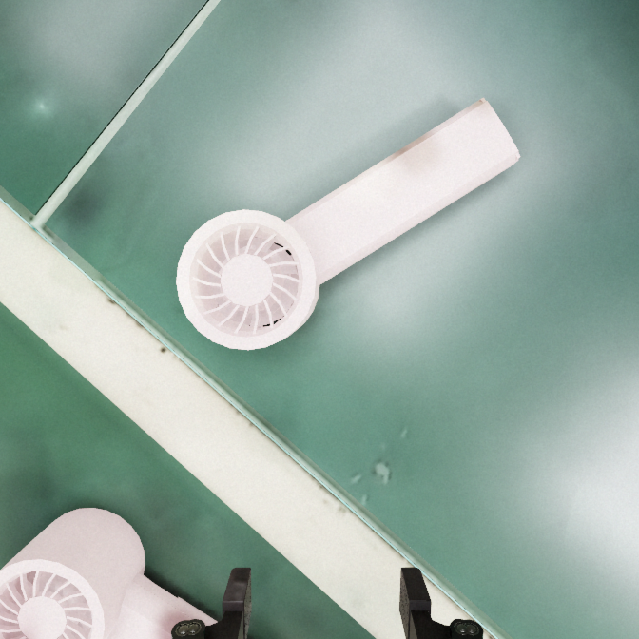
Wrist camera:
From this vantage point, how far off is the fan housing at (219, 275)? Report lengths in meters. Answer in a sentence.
From the viewpoint of this photo, the fan housing at (219, 275) is 0.206 m away.
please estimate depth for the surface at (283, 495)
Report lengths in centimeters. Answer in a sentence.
In camera coordinates, the surface at (283, 495) has a depth of 26.0 cm.
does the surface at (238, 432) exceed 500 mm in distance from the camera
nope
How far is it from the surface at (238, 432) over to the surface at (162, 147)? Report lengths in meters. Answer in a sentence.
The distance separating the surface at (238, 432) and the surface at (162, 147) is roughly 0.157 m.
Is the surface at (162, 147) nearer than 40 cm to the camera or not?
yep
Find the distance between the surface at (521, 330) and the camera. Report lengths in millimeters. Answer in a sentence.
Along the camera's viewing axis, the surface at (521, 330) is 246 mm out.
